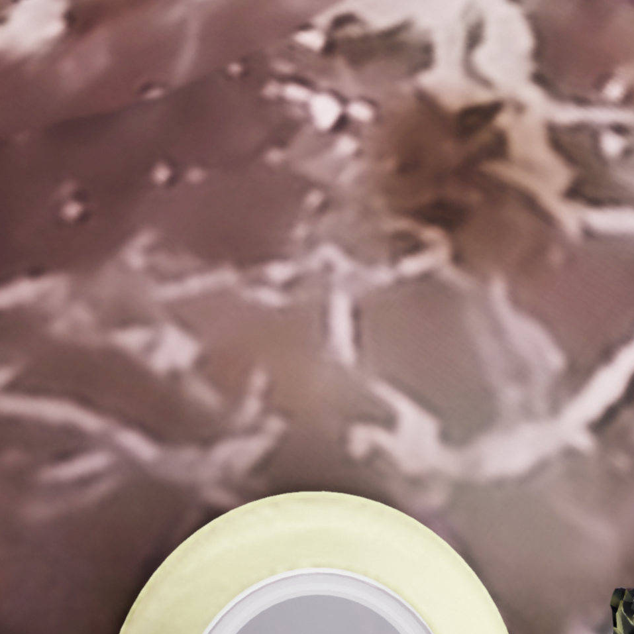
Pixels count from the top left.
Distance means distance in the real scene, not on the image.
**Measure the straight-line distance from the spot at pixel x=598, y=124 to the spot at pixel x=75, y=388. Answer in a sentence.**
The spot at pixel x=598, y=124 and the spot at pixel x=75, y=388 sit about 117 millimetres from each other.

**Of the spot at pixel x=598, y=124 and the spot at pixel x=207, y=492, which one is farther from the camera? Answer in a sentence.**
In terms of distance to the camera, between the spot at pixel x=207, y=492 and the spot at pixel x=598, y=124 the larger belongs to the spot at pixel x=598, y=124.

**At what distance from the camera does the spot at pixel x=75, y=388 appear? Answer in a sentence.**
The distance from the camera to the spot at pixel x=75, y=388 is 140 millimetres.

